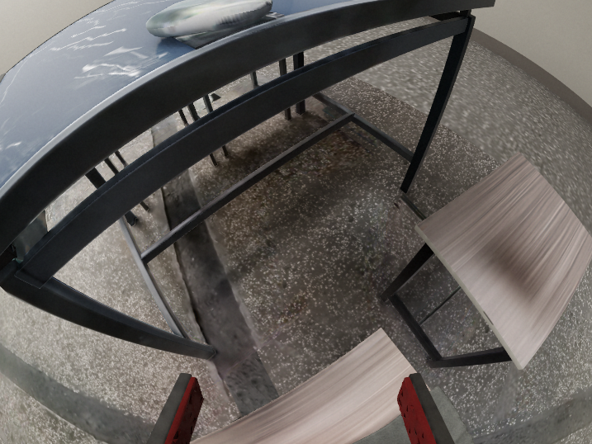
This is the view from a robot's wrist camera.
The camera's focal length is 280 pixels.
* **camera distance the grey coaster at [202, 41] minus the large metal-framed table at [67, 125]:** 3 centimetres
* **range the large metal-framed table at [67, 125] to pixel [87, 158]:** 3 centimetres
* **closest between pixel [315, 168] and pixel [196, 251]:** pixel [196, 251]
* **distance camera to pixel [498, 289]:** 37 centimetres
